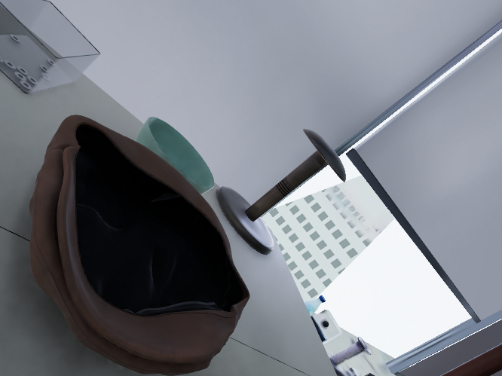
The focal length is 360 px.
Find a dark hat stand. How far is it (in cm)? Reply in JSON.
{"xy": [238, 218], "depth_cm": 67.9}
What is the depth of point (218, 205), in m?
0.69
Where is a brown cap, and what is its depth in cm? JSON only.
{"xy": [90, 216], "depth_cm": 31.4}
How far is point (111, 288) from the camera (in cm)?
31.2
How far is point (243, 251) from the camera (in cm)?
63.2
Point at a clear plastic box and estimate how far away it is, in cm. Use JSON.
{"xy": [34, 41], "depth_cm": 38.2}
